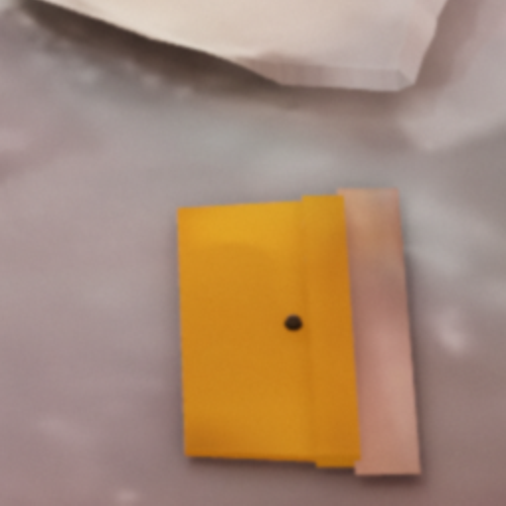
The span of the flat yellow rectangle from edge to edge is 0.12 m.
The camera depth at the flat yellow rectangle is 2.47 m.
